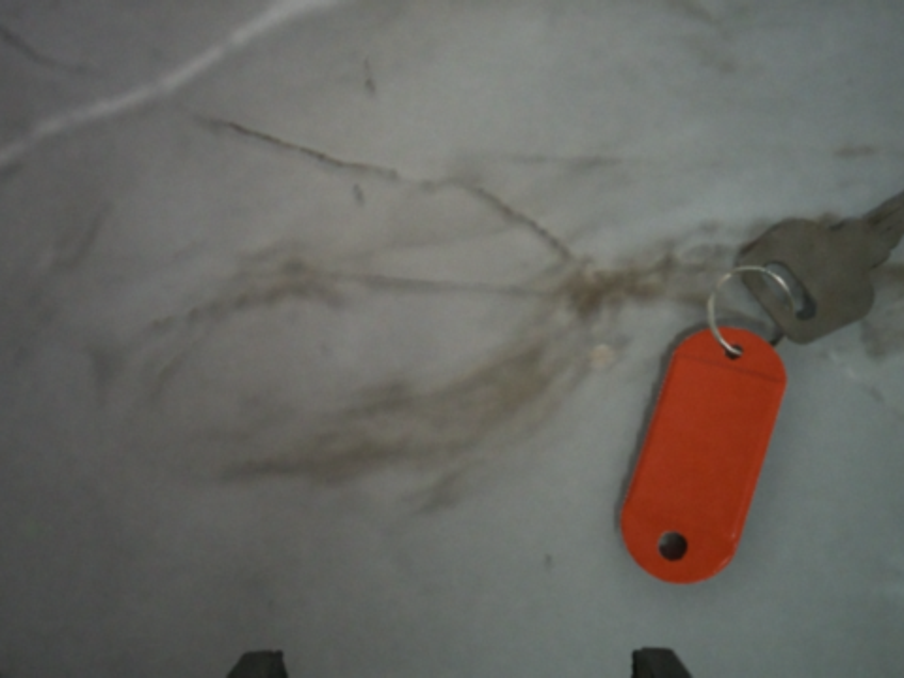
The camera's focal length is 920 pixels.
How far must the arm move sideways so the gripper is aligned with the point at column 874, row 225 in centimeters? Round it. Digits only. Count right as positive.
+8

How far must the arm move sideways so the gripper is aligned with the point at column 270, row 628 in centimeters? Round it. Digits only. Count right as positive.
-4

Forward gap along the gripper's pointing direction between gripper tips and the point at column 270, row 628 in centimeters? Round it. Digits only.
6

